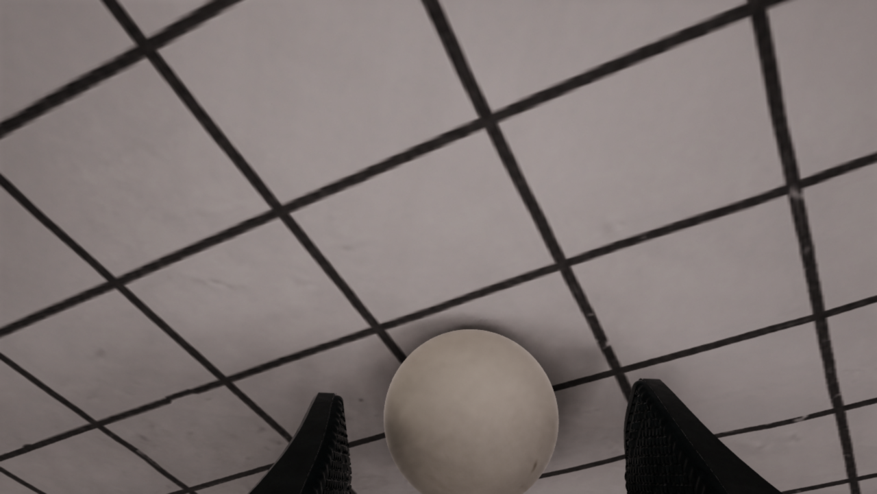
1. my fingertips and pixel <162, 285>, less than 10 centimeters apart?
Yes.
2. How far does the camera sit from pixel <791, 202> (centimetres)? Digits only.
12.9
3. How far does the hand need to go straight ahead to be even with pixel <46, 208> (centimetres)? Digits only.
1.4
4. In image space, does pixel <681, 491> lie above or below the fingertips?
Below.
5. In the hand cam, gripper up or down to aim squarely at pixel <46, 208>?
up
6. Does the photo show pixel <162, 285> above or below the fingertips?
Above.
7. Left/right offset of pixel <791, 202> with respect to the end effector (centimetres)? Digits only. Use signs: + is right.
6.0
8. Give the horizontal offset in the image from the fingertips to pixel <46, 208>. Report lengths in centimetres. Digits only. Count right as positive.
-9.4
